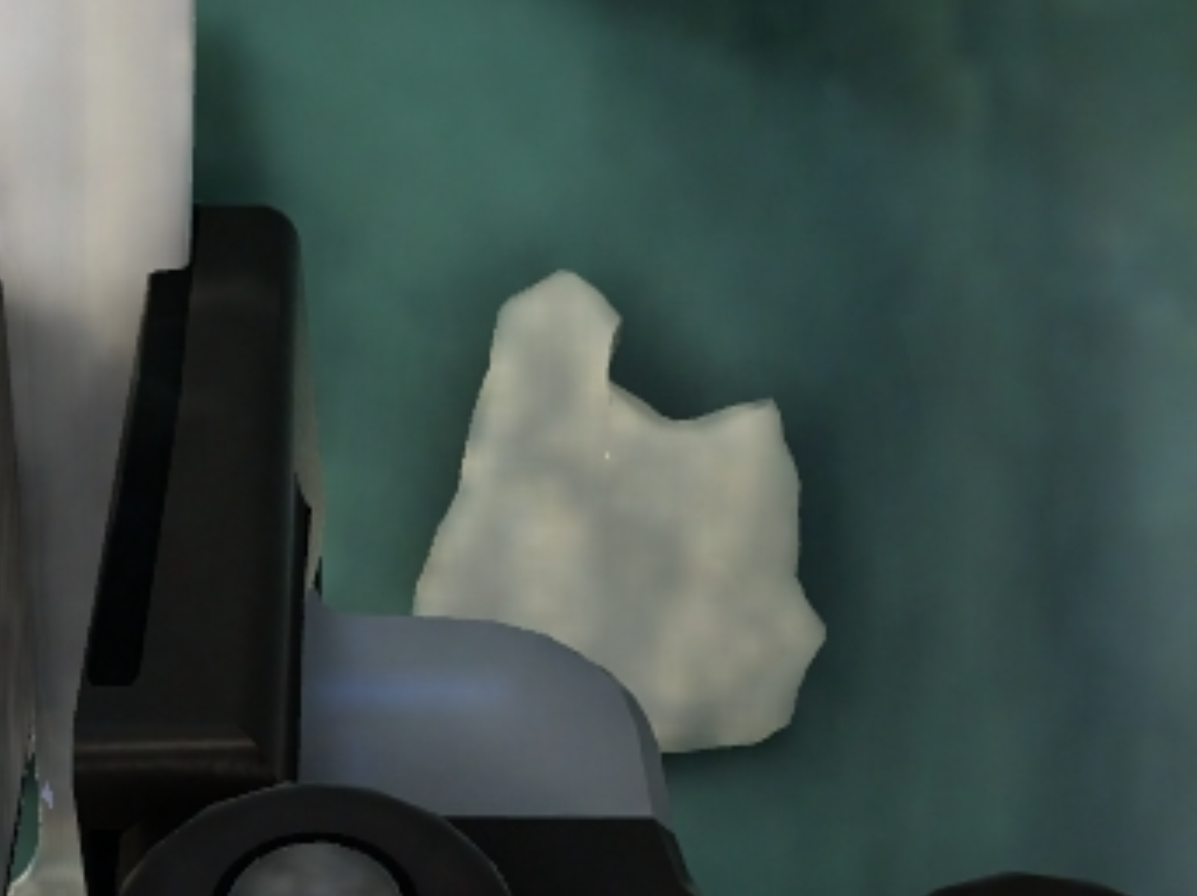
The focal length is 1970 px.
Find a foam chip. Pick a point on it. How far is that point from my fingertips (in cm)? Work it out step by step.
Where the fingertips would meet: at (117, 392), depth ~ 9.9 cm
Foam chip: at (551, 484), depth ~ 13.5 cm
Ahead = object depth - fingertip depth = 13.5 - 9.9 = 3.6 cm
Right of the fingertips ~ 2.6 cm
Down from the fingertips ~ 0.8 cm
Total distance = sqrt(ahead**2 + right**2 + down**2) = sqrt(3.6**2 + 2.6**2 + 0.8**2) = 4.5 cm
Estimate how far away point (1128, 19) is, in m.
0.109
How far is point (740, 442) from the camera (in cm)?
13.2
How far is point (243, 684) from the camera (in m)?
0.064
